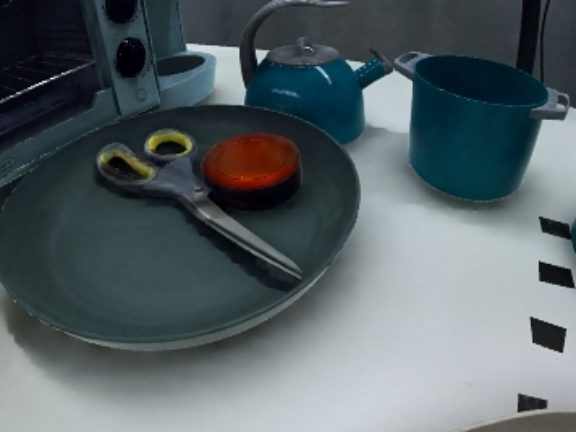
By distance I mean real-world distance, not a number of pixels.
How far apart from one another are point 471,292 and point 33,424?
0.804 ft

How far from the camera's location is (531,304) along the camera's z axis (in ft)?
0.646

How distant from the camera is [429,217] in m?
0.263

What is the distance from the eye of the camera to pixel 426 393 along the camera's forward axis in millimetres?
165

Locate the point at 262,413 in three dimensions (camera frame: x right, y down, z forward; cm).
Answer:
(-0.8, 9.1, 16.1)

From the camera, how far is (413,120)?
0.932 ft

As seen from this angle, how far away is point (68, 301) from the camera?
0.198 m

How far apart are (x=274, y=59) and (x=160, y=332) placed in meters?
0.249

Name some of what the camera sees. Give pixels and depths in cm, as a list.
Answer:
- deep teal pot (452, 135): 24.7 cm
- teal kettle (271, 83): 31.9 cm
- red disc (243, 175): 26.3 cm
- scissors (175, 180): 27.4 cm

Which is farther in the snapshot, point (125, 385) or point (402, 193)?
point (402, 193)

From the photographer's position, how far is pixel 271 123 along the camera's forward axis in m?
0.325

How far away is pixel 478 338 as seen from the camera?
0.607 ft

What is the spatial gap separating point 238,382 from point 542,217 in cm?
24.3

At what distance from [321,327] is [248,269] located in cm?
5.6

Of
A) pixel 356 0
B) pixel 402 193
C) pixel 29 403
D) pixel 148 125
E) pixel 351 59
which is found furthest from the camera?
pixel 351 59

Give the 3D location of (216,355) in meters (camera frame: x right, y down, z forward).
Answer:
(-0.034, 0.071, 0.185)

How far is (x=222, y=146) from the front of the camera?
294 millimetres

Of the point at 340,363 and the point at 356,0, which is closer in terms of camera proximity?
the point at 340,363
